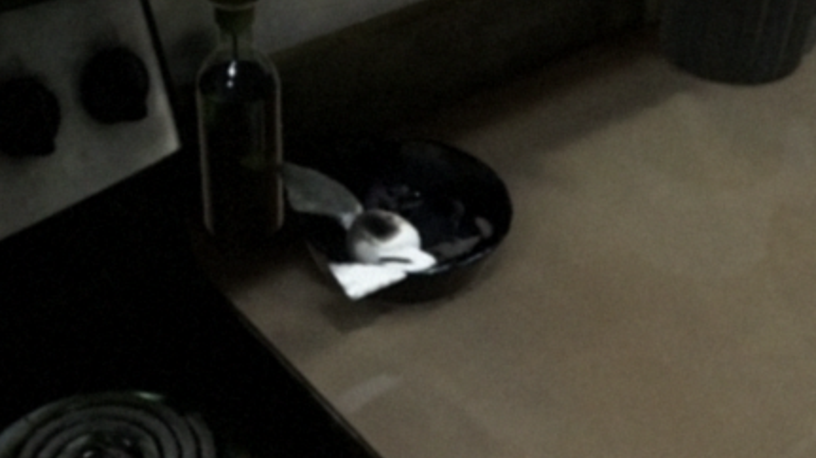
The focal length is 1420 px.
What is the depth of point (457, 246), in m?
1.13
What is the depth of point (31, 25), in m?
0.95
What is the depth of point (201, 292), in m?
1.11
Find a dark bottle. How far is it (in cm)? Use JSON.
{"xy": [245, 178], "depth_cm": 112.3}
